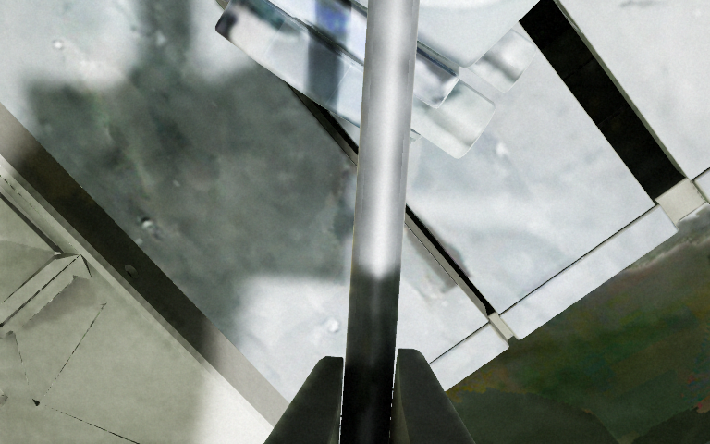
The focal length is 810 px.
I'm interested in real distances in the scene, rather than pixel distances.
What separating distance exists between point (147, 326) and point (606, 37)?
0.882ft

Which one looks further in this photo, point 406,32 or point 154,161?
point 154,161

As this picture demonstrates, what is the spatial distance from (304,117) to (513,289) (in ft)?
0.336

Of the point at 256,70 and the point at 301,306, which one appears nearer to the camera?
the point at 256,70

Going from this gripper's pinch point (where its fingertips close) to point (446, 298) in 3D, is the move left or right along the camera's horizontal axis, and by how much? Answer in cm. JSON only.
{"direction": "right", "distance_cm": 3.3}

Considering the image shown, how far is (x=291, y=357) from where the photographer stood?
0.323 metres

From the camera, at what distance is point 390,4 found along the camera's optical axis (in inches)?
4.21

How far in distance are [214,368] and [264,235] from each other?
0.489 ft

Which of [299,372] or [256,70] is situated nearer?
[256,70]

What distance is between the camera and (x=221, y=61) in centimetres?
28.6

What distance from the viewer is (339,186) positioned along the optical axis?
0.299 m

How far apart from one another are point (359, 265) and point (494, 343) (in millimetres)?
218

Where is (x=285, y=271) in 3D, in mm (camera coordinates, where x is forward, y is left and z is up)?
(311, 27, -19)

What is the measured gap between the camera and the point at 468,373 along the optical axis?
0.323 metres

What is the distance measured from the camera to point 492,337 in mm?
317

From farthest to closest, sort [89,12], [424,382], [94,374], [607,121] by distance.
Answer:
[94,374] > [607,121] > [89,12] > [424,382]

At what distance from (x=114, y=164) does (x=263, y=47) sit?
15.3 centimetres

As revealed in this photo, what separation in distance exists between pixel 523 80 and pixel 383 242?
0.623ft

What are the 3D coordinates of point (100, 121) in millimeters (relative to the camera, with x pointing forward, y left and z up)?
(294, 92, 36)

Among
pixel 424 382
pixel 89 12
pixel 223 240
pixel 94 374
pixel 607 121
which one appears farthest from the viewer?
pixel 94 374

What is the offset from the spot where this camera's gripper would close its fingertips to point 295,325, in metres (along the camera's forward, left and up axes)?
(0.203, 0.025, -0.017)

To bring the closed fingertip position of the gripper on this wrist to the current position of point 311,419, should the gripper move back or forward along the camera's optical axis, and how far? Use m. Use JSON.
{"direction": "back", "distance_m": 0.024}

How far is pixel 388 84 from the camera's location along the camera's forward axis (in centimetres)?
10.8

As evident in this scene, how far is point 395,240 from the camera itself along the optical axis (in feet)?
0.363

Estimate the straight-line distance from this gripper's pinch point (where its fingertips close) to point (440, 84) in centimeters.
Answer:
7.1

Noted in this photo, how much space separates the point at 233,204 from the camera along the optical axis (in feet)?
0.994

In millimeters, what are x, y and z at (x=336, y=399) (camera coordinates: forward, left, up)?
(98, 2, -21)
